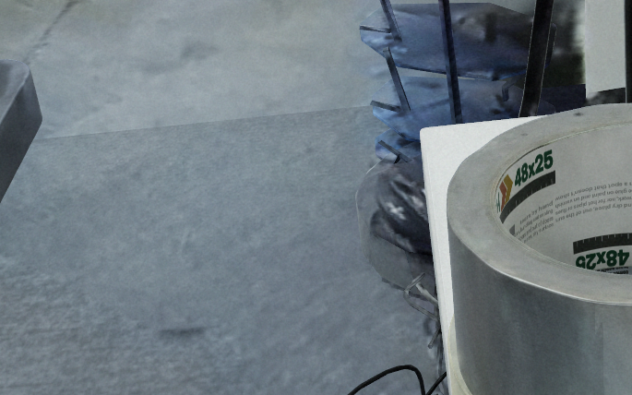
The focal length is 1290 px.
Prompt: Between the surface at (581, 232) and the surface at (399, 199), which is at greater depth?
Response: the surface at (399, 199)

Prompt: Which is the far one, the surface at (584, 125) or the surface at (318, 252)?
Response: the surface at (318, 252)

Prompt: nearer the camera? the surface at (486, 47) or the surface at (465, 209)
Response: the surface at (465, 209)

Prompt: The surface at (482, 172) is how far from the camera?
Response: 35.5 centimetres

Prompt: If you stretched a string from the surface at (584, 125) straight to the surface at (482, 172), how long would it be?
Response: 3.8 centimetres

